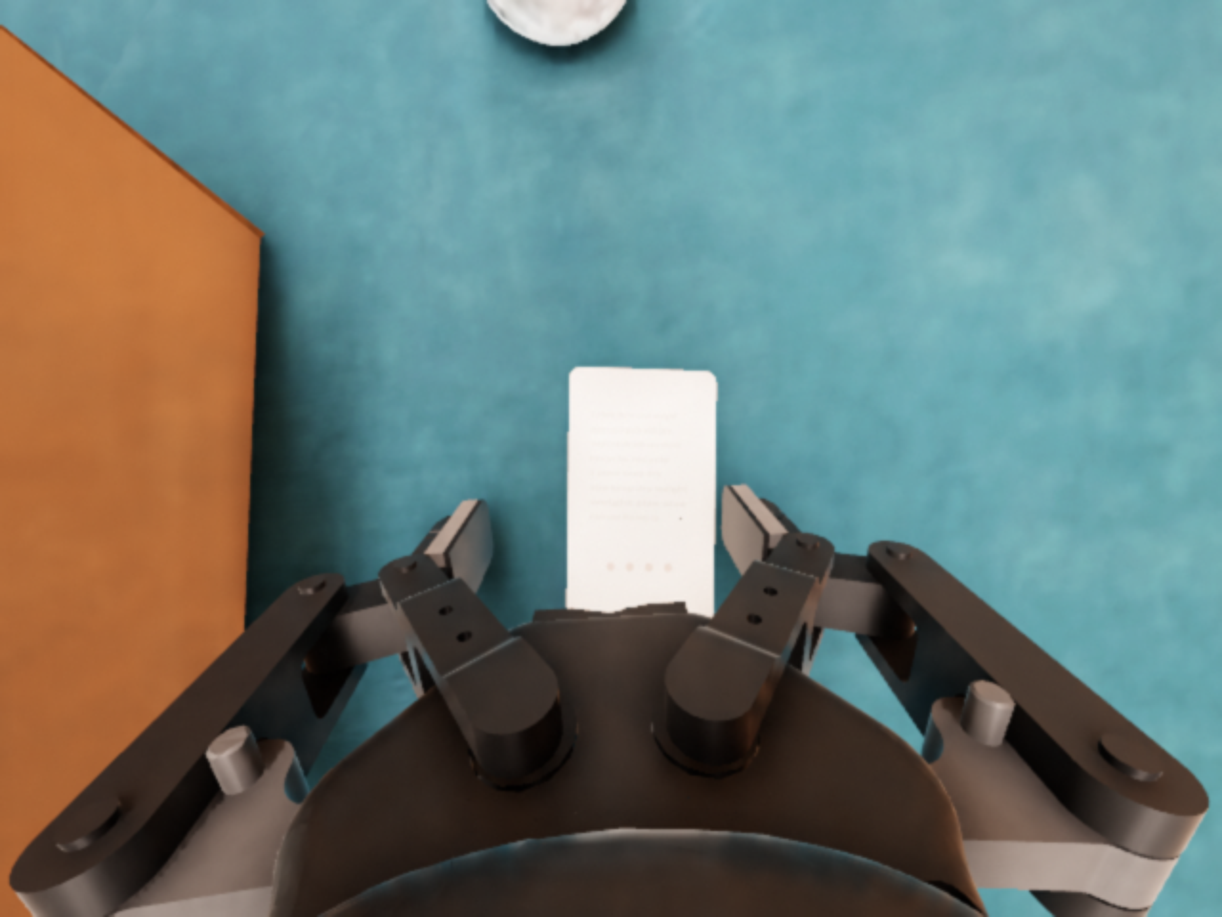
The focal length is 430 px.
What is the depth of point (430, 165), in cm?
16.7
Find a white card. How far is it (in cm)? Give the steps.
Position in the image: (631, 486)
Edges: (569, 490), (713, 492)
Span in pixels = √((713 − 569)² + (492 − 490)²) = 144 px
Physical span ≈ 5.6 cm
Depth = focal length × physical span ÷ span in pixels = 430 × 5.6 ÷ 144 = 16.7 cm
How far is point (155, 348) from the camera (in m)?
0.125
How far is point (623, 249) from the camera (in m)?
0.167
